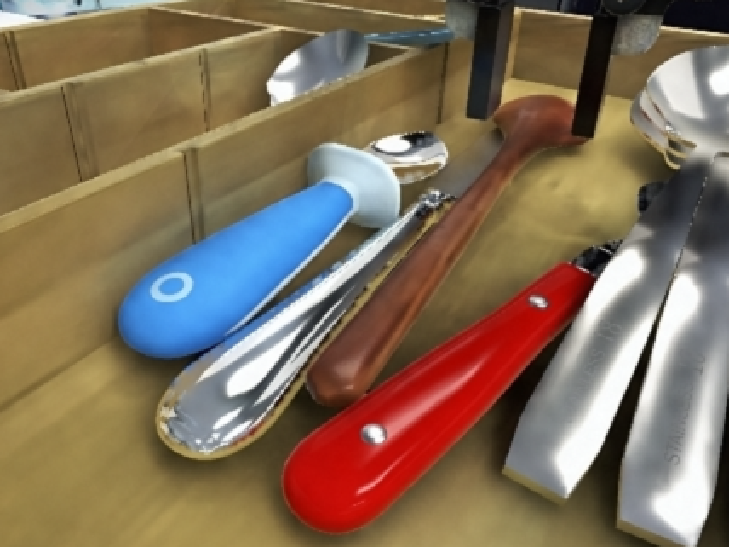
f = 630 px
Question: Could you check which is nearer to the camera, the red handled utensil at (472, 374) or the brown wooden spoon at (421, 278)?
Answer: The red handled utensil

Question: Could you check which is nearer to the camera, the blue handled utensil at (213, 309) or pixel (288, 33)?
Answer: The blue handled utensil at (213, 309)

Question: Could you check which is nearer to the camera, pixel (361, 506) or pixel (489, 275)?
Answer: Pixel (361, 506)

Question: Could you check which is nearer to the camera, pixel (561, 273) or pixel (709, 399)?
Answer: Pixel (709, 399)

